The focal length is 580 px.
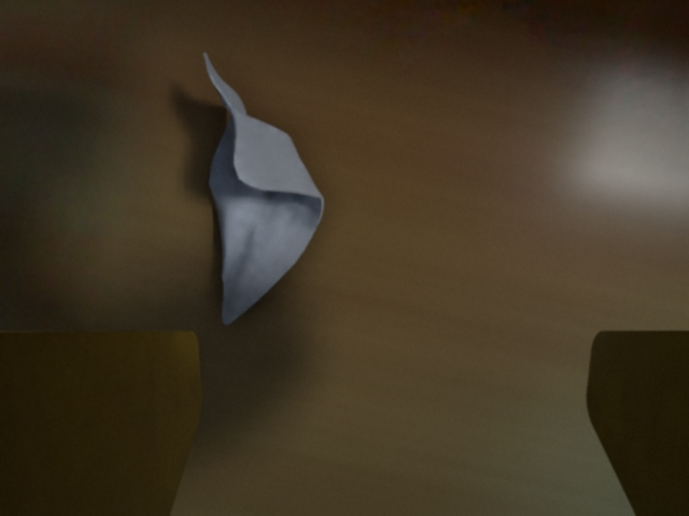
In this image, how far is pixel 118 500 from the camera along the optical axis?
64 millimetres

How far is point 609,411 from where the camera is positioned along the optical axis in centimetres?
8.8

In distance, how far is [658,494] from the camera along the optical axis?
0.076 metres

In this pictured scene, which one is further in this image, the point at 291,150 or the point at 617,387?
the point at 291,150

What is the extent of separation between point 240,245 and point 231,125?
3.8 centimetres

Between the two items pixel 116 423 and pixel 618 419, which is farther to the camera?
pixel 618 419

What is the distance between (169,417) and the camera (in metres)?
0.081

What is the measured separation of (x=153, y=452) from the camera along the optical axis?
0.075 meters

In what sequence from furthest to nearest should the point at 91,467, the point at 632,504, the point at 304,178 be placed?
the point at 304,178 > the point at 632,504 > the point at 91,467

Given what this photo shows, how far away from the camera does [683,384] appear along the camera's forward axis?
7.0cm

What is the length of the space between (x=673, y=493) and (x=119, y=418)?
6.7 centimetres

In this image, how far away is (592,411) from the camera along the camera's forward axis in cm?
9.4

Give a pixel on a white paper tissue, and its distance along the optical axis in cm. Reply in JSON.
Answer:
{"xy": [270, 180], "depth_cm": 15.9}

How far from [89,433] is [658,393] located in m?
0.068

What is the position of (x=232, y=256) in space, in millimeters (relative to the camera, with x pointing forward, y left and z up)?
(189, 36, 0)

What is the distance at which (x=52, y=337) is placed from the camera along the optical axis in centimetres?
5.1

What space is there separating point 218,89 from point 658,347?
126 millimetres

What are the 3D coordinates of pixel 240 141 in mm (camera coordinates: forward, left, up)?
(156, 28, 31)
